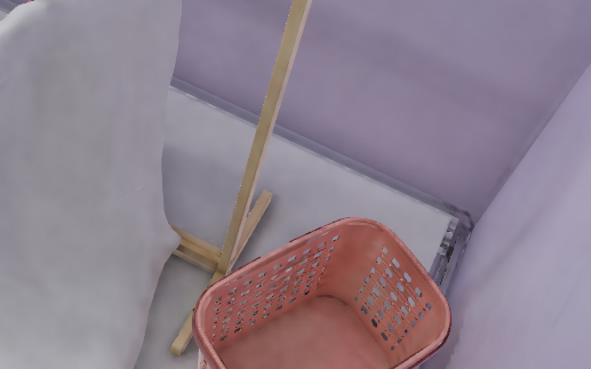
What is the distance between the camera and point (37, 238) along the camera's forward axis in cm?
125.5

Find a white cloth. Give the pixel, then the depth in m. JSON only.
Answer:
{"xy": [42, 299], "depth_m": 1.261}

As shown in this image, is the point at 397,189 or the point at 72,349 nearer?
the point at 72,349

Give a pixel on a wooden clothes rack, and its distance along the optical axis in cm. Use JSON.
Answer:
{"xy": [296, 18], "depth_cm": 99.0}

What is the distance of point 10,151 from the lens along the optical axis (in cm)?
116.9

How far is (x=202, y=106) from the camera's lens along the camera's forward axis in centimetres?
158.4

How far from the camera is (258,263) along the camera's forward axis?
1.25m

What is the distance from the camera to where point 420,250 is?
1.52m

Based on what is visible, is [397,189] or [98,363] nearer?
[98,363]

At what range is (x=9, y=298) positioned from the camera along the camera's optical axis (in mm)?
1244

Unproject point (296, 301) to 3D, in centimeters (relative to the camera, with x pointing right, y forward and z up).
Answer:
(0.1, 141.1, -15.5)

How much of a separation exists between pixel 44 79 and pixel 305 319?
0.50 meters

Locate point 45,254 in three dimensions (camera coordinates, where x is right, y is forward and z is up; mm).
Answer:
(-301, 1265, -84)

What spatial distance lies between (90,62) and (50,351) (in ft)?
1.15

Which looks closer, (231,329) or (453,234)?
(231,329)

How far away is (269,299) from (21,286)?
31.1 centimetres

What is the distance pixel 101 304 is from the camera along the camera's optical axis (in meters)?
1.27

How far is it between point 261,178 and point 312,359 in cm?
28.6

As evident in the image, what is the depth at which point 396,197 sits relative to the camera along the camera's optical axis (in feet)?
5.13
